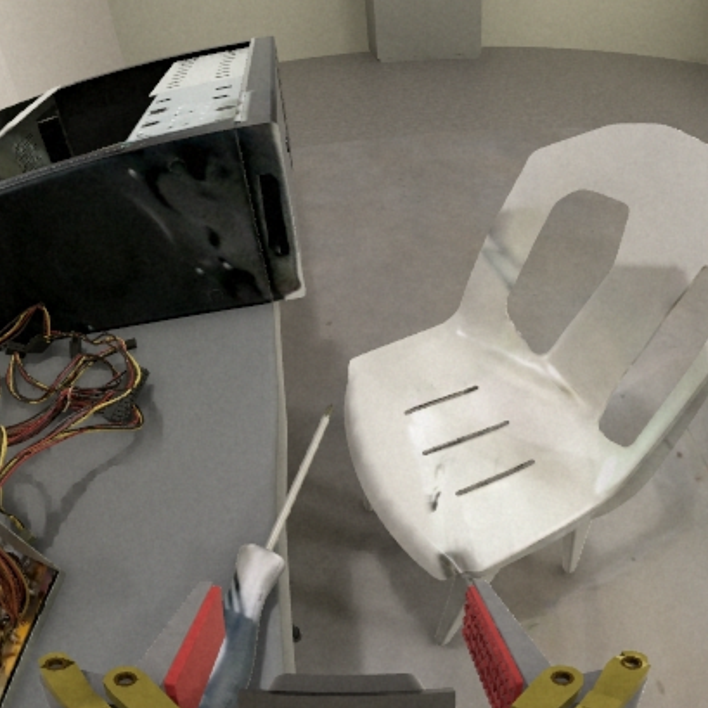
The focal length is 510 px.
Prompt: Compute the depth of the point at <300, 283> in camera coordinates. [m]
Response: 0.453 m

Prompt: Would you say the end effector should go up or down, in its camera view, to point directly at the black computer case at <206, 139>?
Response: Up

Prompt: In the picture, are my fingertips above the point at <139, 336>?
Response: No

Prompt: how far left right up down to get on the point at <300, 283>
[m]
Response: Left by 0.037 m, then up by 0.141 m

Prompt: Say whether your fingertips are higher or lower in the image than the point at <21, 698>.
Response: Higher

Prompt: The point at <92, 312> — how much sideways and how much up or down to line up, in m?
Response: Left by 0.237 m, then up by 0.117 m

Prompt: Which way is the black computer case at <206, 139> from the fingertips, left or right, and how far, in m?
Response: Left by 0.100 m

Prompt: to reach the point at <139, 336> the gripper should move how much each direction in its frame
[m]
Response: Left by 0.190 m, then up by 0.094 m, then forward by 0.282 m

